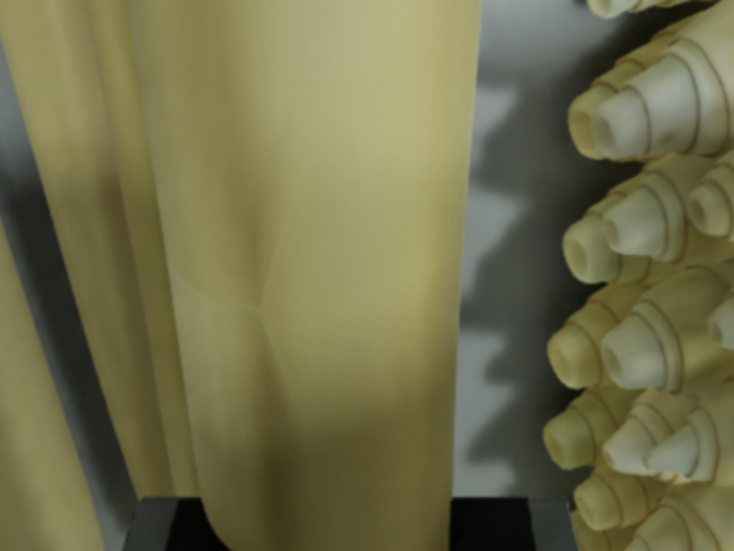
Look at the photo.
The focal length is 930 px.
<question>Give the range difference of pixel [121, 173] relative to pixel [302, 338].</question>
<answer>95 mm</answer>
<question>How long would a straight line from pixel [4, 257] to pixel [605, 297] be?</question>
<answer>170 mm</answer>
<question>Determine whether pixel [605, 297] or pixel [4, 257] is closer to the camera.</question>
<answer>pixel [4, 257]</answer>
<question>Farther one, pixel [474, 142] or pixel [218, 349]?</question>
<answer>pixel [474, 142]</answer>
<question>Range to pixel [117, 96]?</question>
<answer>169 mm</answer>
